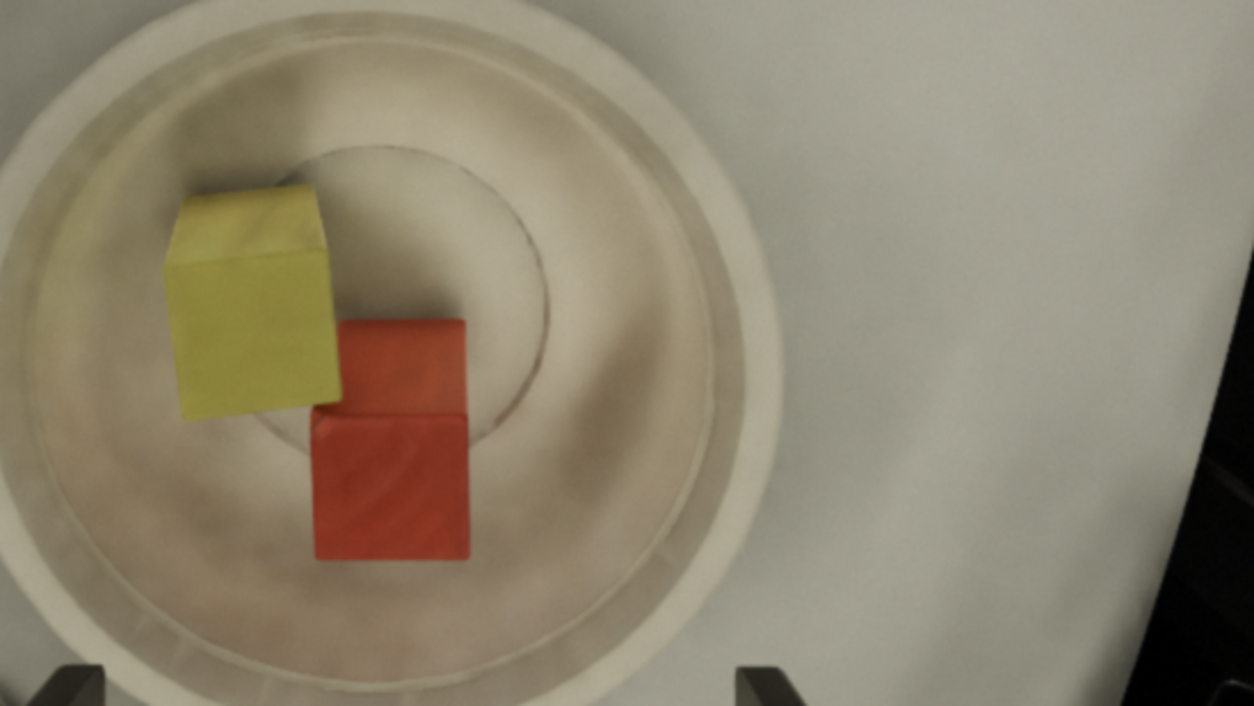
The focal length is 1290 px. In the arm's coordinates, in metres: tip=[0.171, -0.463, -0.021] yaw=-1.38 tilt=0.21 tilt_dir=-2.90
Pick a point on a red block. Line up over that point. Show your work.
Red block: at (416, 414)
Spot straight below the gripper: (430, 548)
Error right in the image ≈ -0.002 m
Error up in the image ≈ 0.026 m
Image right, in the arm's axes = (cos(yaw), sin(yaw)) = (cos(-1.38), sin(-1.38)) = (0.190, -0.982)
Image up, in the arm's axes = (-sin(yaw), cos(yaw)) = (0.982, 0.190)
Move = error right * image right + error up * image up = -0.002 * (0.190, -0.982) + 0.026 * (0.982, 0.190) = (0.025, 0.007) m
New position = tip + move = (0.171, -0.463) + (0.025, 0.007) = (0.196, -0.456) m
Distance to move = sqrt(0.025^2 + 0.007^2) = 0.026 m
Lined up already (within 0.02 m)? 0.026 >= 0.02, so no
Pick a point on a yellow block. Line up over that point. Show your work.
Yellow block: at (261, 286)
Spot straight below the gripper: (430, 548)
Error right in the image ≈ -0.029 m
Error up in the image ≈ 0.050 m
Image right, in the arm's axes = (cos(yaw), sin(yaw)) = (cos(-1.38), sin(-1.38)) = (0.190, -0.982)
Image up, in the arm's axes = (-sin(yaw), cos(yaw)) = (0.982, 0.190)
Move = error right * image right + error up * image up = -0.029 * (0.190, -0.982) + 0.050 * (0.982, 0.190) = (0.044, 0.038) m
New position = tip + move = (0.171, -0.463) + (0.044, 0.038) = (0.215, -0.425) m
Distance to move = sqrt(0.044^2 + 0.038^2) = 0.058 m
Lined up already (within 0.02 m)? 0.058 >= 0.02, so no
